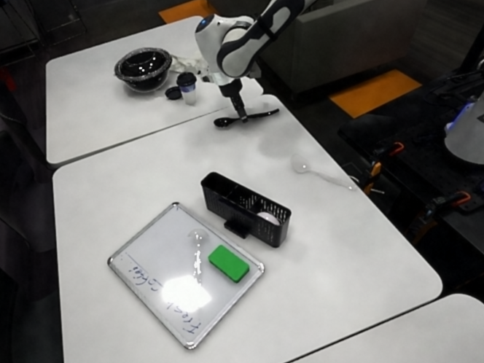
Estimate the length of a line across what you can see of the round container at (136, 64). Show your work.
Physical size ≈ 25.0 cm
Opposite edges: (114, 70), (170, 56)
Size in pixels = sqrt((170 - 114)^2 + (70 - 56)^2) = 58 px
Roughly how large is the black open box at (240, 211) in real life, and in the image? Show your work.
Physical size ≈ 26.1 cm
Opposite edges: (202, 192), (287, 234)
Size in pixels = sqrt((287 - 202)^2 + (234 - 192)^2) = 95 px
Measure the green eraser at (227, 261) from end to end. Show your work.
Physical size ≈ 10.5 cm
Opposite edges: (214, 250), (244, 276)
Size in pixels = sqrt((244 - 214)^2 + (276 - 250)^2) = 40 px
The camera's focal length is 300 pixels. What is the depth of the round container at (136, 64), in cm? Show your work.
Distance from the camera = focal length * physical size / size in pixels = 300 * 25.0 / 58 = 129.3 cm
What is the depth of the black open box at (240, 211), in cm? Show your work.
Distance from the camera = focal length * physical size / size in pixels = 300 * 26.1 / 95 = 82.4 cm
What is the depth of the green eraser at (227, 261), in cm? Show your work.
Distance from the camera = focal length * physical size / size in pixels = 300 * 10.5 / 40 = 78.8 cm
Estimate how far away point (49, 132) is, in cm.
128.4
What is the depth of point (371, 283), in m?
0.727
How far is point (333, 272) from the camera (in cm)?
75.6
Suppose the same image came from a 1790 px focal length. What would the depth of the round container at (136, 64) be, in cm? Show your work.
Distance from the camera = focal length * physical size / size in pixels = 1790 * 25.0 / 58 = 771.6 cm
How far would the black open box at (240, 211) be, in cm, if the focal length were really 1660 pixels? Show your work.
Distance from the camera = focal length * physical size / size in pixels = 1660 * 26.1 / 95 = 456.1 cm
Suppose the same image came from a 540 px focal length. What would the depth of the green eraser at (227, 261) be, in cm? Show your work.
Distance from the camera = focal length * physical size / size in pixels = 540 * 10.5 / 40 = 141.8 cm
